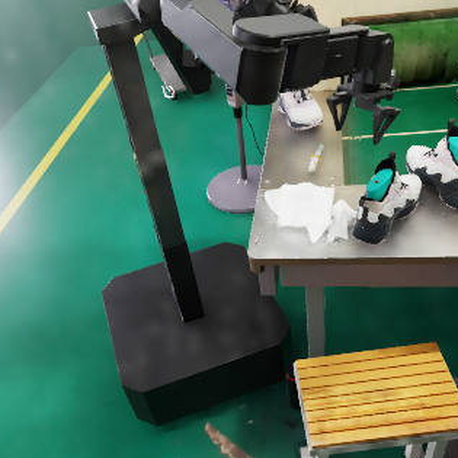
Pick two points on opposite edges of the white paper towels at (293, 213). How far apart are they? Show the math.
True span: about 13.9 cm
Endpoints: (274, 213), (329, 213)
Span in pixels = 329 - 274 = 55 px
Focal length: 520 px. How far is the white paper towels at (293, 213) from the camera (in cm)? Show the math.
Distance from the camera = focal length * true span / span in pixels = 520 * 13.9 / 55 = 131.4 cm
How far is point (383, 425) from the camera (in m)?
1.185
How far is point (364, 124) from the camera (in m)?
1.714
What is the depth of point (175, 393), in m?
1.720
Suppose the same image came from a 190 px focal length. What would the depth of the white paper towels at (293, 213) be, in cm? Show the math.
Distance from the camera = focal length * true span / span in pixels = 190 * 13.9 / 55 = 48.0 cm
